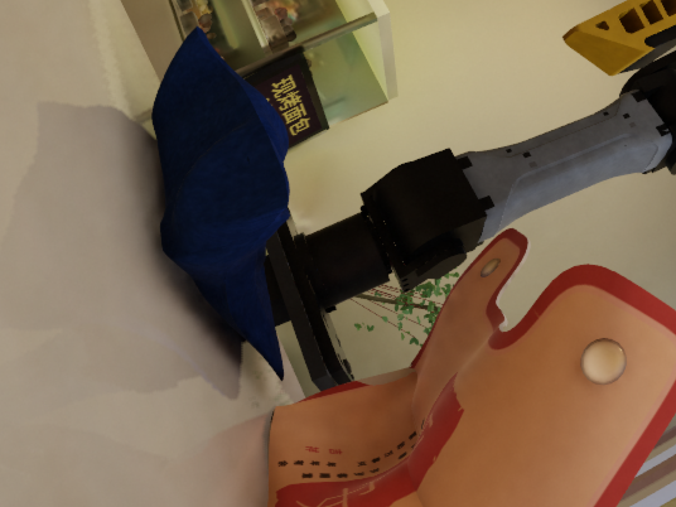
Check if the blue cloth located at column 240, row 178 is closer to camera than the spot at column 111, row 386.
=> nope
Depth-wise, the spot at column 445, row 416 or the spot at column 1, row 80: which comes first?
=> spot at column 1, row 80
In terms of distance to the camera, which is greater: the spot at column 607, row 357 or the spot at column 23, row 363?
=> spot at column 607, row 357
